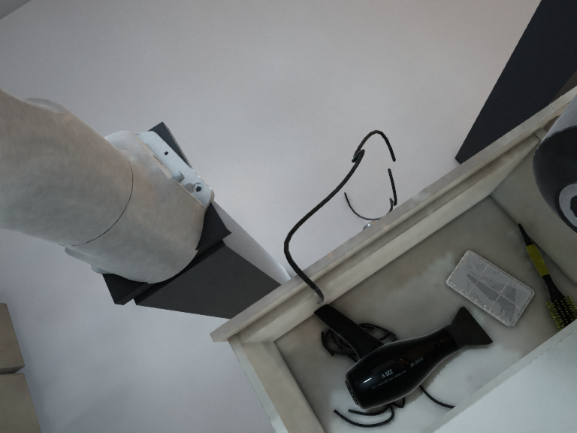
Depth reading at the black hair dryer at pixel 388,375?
0.58m.
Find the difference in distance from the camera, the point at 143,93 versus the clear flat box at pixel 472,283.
1.09m.
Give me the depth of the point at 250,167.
1.52m.
